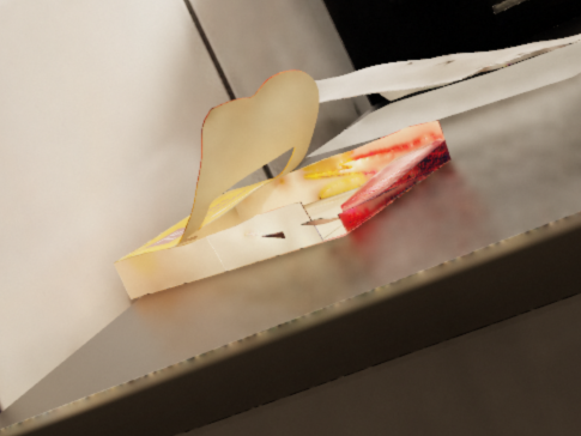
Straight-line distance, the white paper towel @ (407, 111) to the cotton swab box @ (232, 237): 0.223 m.
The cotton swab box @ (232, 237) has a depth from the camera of 0.718 m.
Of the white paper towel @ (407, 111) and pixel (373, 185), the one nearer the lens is pixel (373, 185).
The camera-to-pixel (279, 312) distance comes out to 0.593 m.
